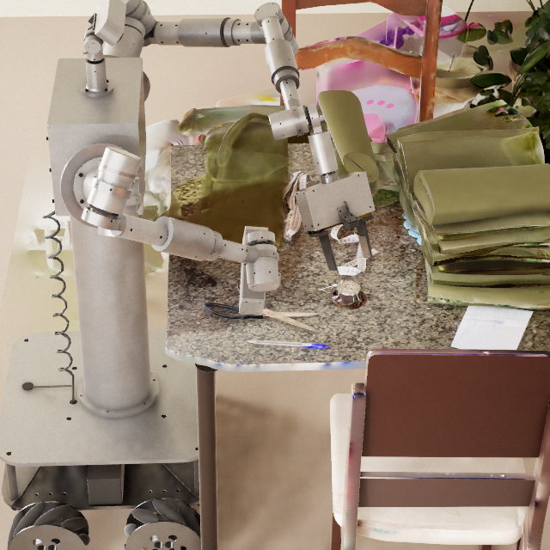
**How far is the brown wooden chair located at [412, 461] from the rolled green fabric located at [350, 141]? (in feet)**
2.5 feet.

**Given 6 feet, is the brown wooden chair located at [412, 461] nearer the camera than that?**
No.

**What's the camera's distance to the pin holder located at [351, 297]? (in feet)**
9.8 feet.

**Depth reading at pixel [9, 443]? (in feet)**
10.8 feet.

